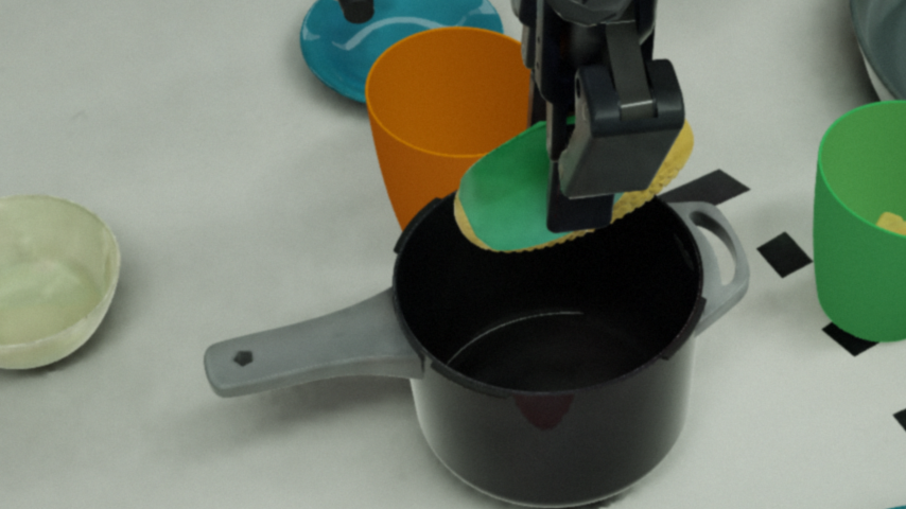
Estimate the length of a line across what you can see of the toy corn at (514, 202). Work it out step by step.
True size ≈ 3.6 cm
Edge pixels: (491, 150), (535, 248)
Apparent size = √((535 - 491)² + (248 - 150)²) = 107 px
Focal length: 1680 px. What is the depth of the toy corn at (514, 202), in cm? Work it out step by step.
Distance = focal length × true size / apparent size = 1680 × 3.6 / 107 = 56.5 cm
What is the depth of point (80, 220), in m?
0.702
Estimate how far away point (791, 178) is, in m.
0.769
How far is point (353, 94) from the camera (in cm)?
78.1
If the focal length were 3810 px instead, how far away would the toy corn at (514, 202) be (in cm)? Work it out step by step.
Distance = focal length × true size / apparent size = 3810 × 3.6 / 107 = 128.2 cm
